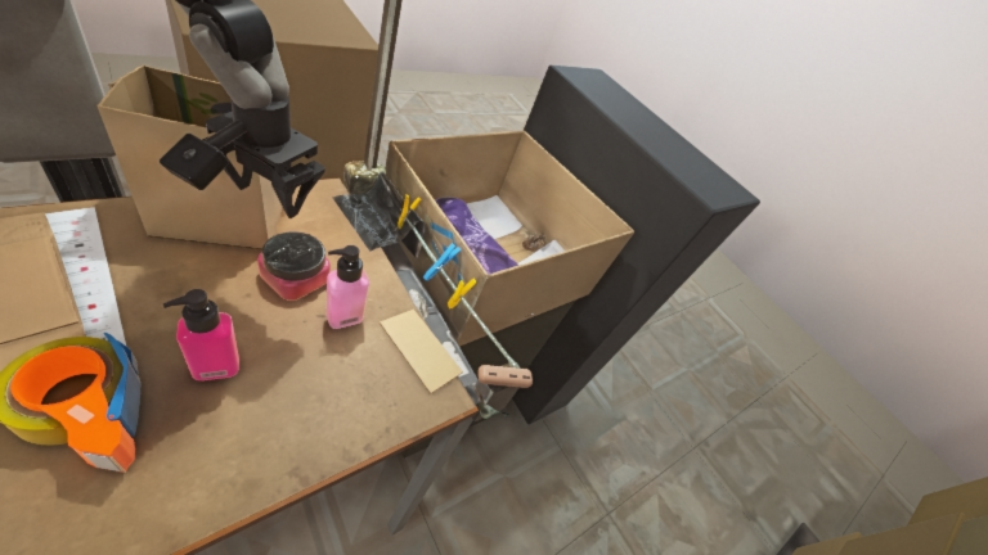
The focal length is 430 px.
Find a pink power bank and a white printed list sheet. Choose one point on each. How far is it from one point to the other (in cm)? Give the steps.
Pink power bank: pixel (515, 374), depth ≈ 68.2 cm
White printed list sheet: pixel (93, 264), depth ≈ 63.6 cm
Gap across the image ≈ 64.7 cm
Depth gap = 68.2 - 63.6 = 4.6 cm
Straight-line distance = sqrt(gap across the image^2 + depth gap^2) = sqrt(64.7^2 + 4.6^2) = 64.9 cm
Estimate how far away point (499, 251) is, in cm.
108.5
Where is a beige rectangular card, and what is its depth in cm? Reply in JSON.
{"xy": [408, 341], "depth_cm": 71.2}
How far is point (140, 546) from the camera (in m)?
0.453
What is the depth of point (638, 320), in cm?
131.6
